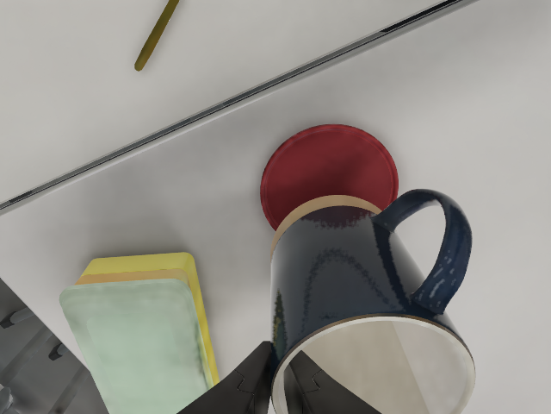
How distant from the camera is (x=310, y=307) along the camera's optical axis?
140 millimetres

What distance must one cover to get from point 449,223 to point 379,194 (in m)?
0.105

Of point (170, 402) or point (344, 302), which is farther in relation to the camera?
point (170, 402)

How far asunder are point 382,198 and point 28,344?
3.794 feet

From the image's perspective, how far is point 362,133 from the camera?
0.735ft

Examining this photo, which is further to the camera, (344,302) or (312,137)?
(312,137)

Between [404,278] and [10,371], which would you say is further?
[10,371]

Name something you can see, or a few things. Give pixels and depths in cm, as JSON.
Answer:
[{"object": "dark blue mug", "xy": [392, 349], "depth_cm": 19.4}, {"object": "gold spoon", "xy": [145, 49], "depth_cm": 20.4}]

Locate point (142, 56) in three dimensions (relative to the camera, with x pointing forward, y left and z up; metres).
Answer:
(0.206, 0.073, 0.083)

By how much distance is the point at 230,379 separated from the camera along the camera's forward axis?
122 millimetres

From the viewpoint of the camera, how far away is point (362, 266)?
0.150m

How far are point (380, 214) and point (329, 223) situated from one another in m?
0.027

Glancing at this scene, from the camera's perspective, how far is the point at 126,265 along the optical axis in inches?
10.16

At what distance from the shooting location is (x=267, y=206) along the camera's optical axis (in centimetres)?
24.8

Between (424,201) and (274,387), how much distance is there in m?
0.103

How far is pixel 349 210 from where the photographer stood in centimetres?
19.5

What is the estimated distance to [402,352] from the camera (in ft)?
0.618

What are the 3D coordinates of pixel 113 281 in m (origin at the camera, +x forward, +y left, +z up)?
(0.242, 0.105, -0.048)
